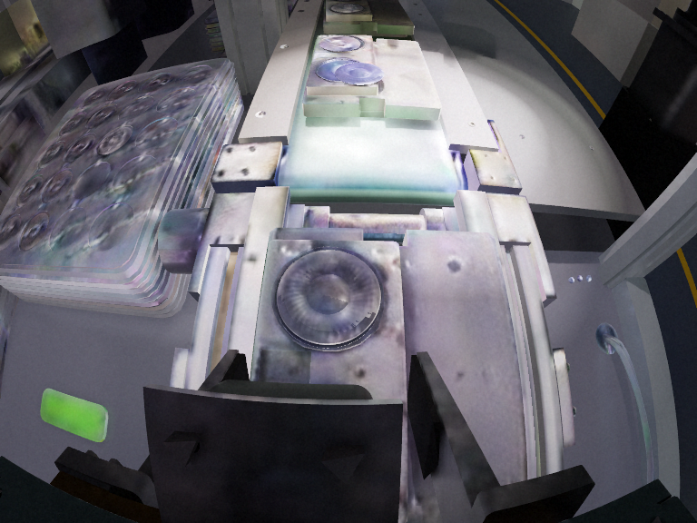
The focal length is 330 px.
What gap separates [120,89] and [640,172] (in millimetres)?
824

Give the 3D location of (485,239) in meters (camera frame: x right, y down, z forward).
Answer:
(0.075, -0.012, 0.171)

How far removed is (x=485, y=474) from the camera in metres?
0.062

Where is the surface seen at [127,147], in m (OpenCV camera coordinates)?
(-0.229, -0.118, 0.278)

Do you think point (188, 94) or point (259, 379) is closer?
point (259, 379)

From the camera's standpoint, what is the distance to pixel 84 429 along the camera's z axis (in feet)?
0.710

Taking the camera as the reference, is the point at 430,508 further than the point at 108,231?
No

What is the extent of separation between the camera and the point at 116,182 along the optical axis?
0.256m

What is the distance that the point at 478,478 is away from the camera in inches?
2.40

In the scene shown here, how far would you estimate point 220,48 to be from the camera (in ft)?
1.788

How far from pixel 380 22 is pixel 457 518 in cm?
49.4

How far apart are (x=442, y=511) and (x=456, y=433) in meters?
0.024

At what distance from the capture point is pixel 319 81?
0.265 metres

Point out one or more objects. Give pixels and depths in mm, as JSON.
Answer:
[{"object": "grey round disc", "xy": [333, 291], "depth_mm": 140}]

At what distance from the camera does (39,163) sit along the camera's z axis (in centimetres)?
28.2

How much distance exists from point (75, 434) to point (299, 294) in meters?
0.294

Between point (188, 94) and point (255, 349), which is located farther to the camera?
point (188, 94)

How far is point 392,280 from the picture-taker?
0.485 ft
